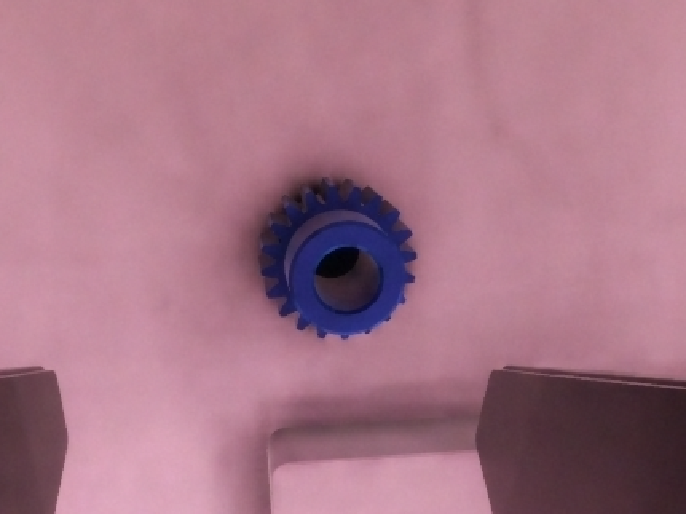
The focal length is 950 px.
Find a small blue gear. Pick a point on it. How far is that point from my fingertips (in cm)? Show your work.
Where the fingertips would meet: pixel (272, 401), depth ≈ 10.7 cm
Small blue gear: pixel (383, 246), depth ≈ 12.2 cm
Forward = object depth − fingertip depth = 12.2 − 10.7 = 1.5 cm
Right of the fingertips ≈ 1.5 cm
Down from the fingertips ≈ -1.9 cm
Distance = √(forward² + right² + down²) = √(1.5² + 1.5² + (-1.9)²) = 2.8 cm
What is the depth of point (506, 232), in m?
0.142
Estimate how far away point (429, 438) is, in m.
0.142
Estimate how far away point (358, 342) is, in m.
0.147
